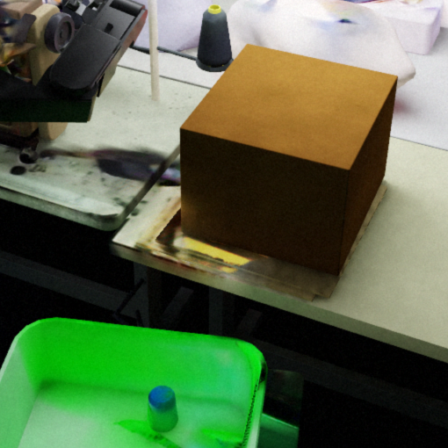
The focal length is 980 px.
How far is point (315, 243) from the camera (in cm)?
193.8
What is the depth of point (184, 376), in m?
2.035
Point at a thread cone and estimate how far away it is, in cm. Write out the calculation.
Position in the image: (217, 22)
Edge pixels: (214, 4), (214, 67)
Size in pixels = 67 − 4 = 63 px
Physical size ≈ 14.7 cm
Distance = focal length × physical size ÷ size in pixels = 980 × 14.7 ÷ 63 = 228.7 cm
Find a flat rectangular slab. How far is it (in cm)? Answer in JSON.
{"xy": [285, 272], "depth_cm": 197.0}
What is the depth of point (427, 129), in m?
2.414
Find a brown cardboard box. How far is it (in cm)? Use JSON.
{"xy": [288, 129], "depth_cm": 191.4}
